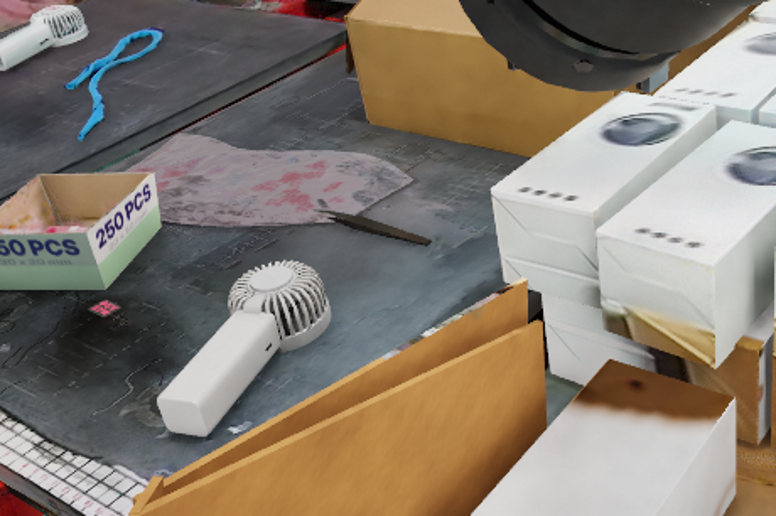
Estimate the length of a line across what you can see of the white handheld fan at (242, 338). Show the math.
Actual span ~ 13.0 cm
Endpoints: (160, 412), (316, 273)
Apparent span = sqrt((316 - 160)**2 + (412 - 273)**2) = 209 px
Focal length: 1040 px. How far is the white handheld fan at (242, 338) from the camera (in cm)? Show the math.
Distance = focal length * actual span / apparent span = 1040 * 13.0 / 209 = 64.7 cm
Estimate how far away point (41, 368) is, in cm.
66.0
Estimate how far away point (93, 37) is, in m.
1.260
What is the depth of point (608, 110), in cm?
63.6
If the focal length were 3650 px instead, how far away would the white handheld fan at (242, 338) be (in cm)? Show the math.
Distance = focal length * actual span / apparent span = 3650 * 13.0 / 209 = 227.0 cm
